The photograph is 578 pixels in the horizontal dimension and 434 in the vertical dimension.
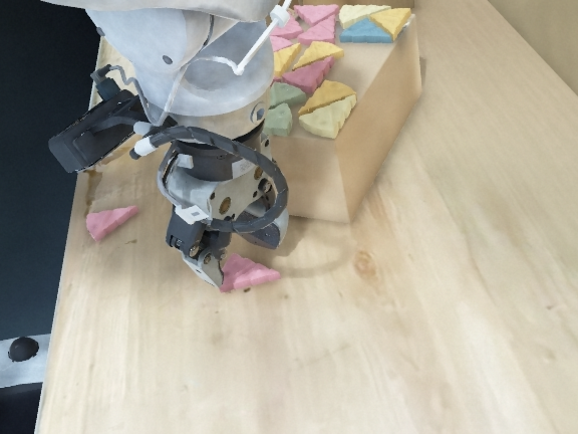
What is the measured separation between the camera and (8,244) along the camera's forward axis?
1388 millimetres

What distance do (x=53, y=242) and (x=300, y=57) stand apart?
0.96 metres

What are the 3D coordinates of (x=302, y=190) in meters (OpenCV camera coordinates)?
(0.011, -0.022, 0.565)

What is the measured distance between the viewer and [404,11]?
632 millimetres

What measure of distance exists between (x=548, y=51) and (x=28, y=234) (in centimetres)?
107.3

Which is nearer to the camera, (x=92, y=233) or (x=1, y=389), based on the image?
(x=92, y=233)

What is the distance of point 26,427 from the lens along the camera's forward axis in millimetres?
1067

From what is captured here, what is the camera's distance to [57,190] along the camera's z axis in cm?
132.6

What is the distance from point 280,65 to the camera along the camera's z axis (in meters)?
0.60

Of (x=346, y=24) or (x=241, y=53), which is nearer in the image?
(x=241, y=53)

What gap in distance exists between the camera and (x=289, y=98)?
1.831 feet

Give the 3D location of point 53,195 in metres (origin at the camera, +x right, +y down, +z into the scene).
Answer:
(-0.466, -0.043, 1.331)

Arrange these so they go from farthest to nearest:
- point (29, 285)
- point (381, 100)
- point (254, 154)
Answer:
point (29, 285)
point (381, 100)
point (254, 154)

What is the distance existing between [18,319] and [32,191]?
0.36 m

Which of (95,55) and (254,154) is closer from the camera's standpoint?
(254,154)

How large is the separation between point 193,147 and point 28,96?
91.0 cm

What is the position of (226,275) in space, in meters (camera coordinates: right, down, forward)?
(-0.051, 0.047, 0.544)

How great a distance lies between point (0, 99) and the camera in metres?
1.20

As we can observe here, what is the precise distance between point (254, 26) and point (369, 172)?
223 mm

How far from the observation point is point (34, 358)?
3.481 feet

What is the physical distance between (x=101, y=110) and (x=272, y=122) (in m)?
0.13

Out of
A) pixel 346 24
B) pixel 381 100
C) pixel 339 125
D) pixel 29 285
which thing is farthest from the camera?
pixel 29 285

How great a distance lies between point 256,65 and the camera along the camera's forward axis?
38.7 centimetres
